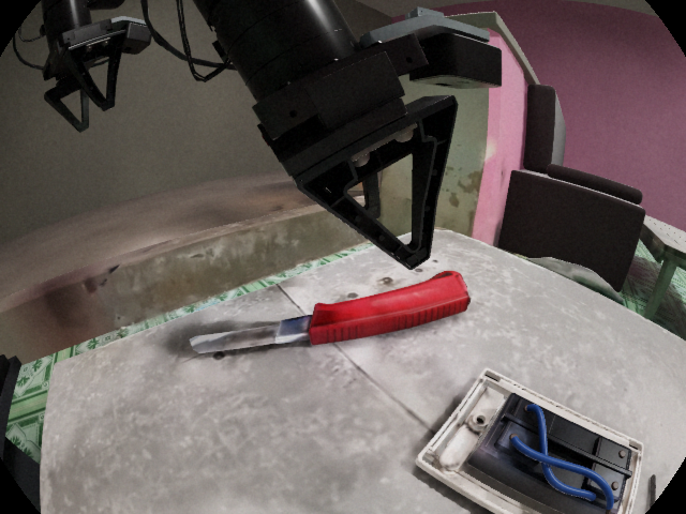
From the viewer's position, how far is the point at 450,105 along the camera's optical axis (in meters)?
0.083

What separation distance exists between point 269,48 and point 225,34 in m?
0.025

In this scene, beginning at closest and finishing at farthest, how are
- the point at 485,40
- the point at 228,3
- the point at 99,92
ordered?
the point at 228,3, the point at 485,40, the point at 99,92

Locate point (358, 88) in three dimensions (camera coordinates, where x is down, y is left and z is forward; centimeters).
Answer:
(-5.4, -0.5, 7.6)

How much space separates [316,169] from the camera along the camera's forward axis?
0.082m

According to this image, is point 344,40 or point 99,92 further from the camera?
point 99,92

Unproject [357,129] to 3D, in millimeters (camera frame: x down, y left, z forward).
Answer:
(-40, -5, 80)

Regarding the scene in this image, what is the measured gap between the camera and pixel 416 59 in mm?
76

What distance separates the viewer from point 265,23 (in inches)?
2.95

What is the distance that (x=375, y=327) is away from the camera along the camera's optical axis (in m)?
0.167

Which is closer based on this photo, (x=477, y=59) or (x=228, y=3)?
(x=228, y=3)

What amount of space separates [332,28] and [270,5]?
0.089 ft

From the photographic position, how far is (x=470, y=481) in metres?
0.079

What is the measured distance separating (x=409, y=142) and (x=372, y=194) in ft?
0.255

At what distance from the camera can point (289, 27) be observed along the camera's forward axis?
3.04 inches

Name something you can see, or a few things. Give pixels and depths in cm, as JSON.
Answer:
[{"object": "electrical switch faceplate", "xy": [537, 453], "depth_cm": 6.4}, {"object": "red handled knife", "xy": [376, 312], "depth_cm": 17.1}]

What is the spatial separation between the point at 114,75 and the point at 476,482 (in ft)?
1.327

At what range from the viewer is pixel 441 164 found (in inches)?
4.13
